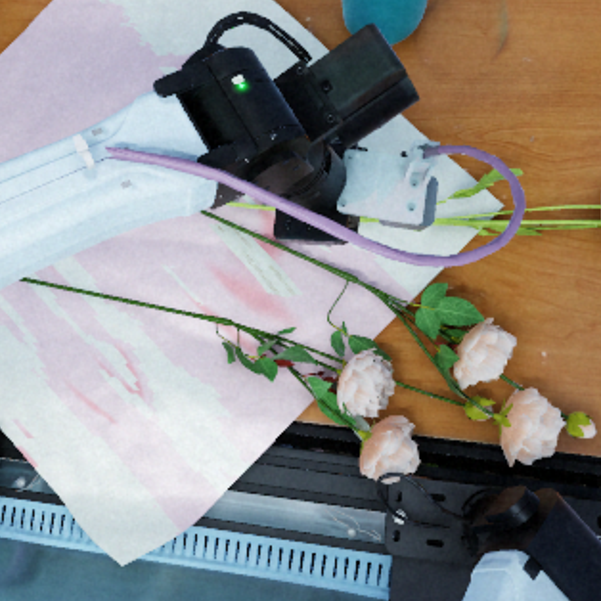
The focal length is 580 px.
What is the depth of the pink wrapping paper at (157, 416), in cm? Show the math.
Physical size ≈ 29.2 cm
Edge pixels: (47, 287), (223, 493)
Apparent size = √((223 - 47)² + (493 - 287)²) = 271 px
Distance = focal length · physical size / apparent size = 580 · 29.2 / 271 = 62.5 cm
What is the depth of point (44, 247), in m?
0.299
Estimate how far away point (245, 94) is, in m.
0.323
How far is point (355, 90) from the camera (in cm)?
36.1
